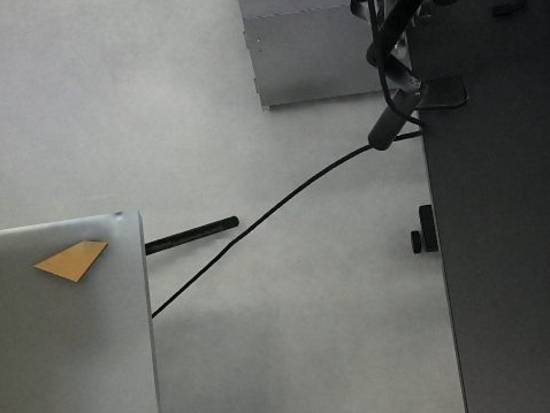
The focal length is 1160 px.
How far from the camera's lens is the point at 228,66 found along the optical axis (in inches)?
75.74

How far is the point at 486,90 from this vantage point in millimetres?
1081

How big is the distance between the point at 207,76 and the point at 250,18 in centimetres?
36.7

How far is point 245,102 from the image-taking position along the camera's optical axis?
6.236 ft

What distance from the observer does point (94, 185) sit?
6.148ft

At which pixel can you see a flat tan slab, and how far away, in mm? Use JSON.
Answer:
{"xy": [65, 261], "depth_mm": 1090}

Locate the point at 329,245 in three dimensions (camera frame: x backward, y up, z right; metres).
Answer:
(-1.815, -0.061, 0.086)

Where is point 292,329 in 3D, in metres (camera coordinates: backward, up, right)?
(-1.778, -0.189, 0.027)

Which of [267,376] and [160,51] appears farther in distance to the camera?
[160,51]

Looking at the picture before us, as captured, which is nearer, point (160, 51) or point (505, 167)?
point (505, 167)

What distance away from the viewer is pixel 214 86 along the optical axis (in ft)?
6.28

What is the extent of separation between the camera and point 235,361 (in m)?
1.77

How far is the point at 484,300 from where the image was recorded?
3.337 feet

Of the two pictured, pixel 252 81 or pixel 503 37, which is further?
pixel 252 81

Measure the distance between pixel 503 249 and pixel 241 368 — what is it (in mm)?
805

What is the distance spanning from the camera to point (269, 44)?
1.64 metres

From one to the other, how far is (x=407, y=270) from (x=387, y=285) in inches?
1.58

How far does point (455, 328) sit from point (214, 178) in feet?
2.96
